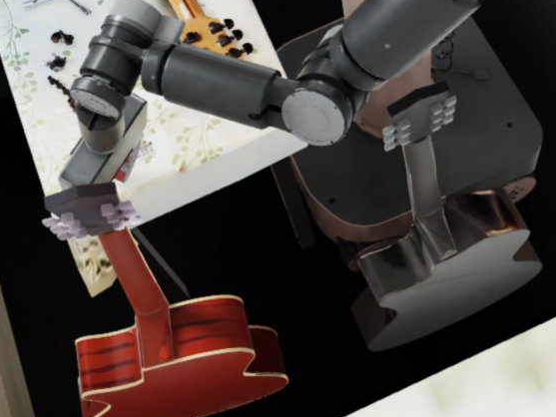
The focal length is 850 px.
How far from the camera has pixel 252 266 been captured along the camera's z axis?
1955 mm

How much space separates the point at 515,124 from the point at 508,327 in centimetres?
43.9

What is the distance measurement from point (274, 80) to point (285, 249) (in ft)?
3.64

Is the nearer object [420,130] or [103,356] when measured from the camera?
[420,130]

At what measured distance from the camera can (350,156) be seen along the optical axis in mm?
1754

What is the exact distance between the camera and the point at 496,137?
172.0cm

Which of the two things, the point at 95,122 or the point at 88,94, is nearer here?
the point at 88,94

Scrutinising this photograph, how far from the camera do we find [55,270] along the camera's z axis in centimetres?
202.5

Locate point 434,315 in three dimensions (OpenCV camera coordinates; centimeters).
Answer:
(31.6, 21.6, 171.0)

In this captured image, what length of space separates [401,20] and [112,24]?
1.053 feet

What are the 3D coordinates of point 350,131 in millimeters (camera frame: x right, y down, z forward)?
(153, -163, 1776)

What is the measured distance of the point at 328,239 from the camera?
195.1 cm

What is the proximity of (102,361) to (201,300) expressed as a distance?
197 millimetres

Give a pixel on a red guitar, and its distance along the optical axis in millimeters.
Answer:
(156, 374), 1407 millimeters

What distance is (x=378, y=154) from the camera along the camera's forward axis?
1.75m

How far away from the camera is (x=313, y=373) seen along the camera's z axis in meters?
1.84

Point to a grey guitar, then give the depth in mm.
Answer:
(480, 252), 1451 mm

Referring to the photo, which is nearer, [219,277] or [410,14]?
[410,14]

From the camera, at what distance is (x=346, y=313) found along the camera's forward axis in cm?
188.0
